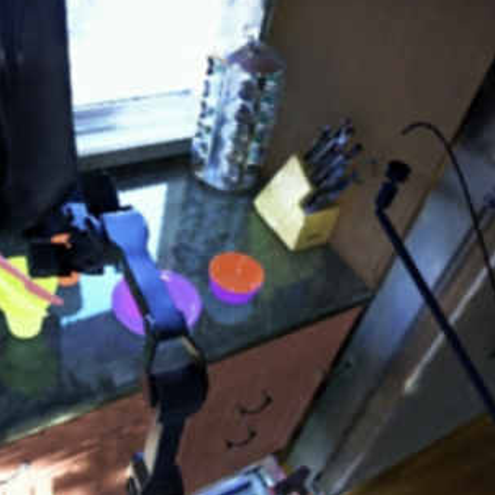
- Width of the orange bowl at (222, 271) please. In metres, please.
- 0.1 m.
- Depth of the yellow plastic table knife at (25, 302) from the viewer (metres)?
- 1.1 m.
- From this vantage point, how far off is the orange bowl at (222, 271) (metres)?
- 1.4 m.
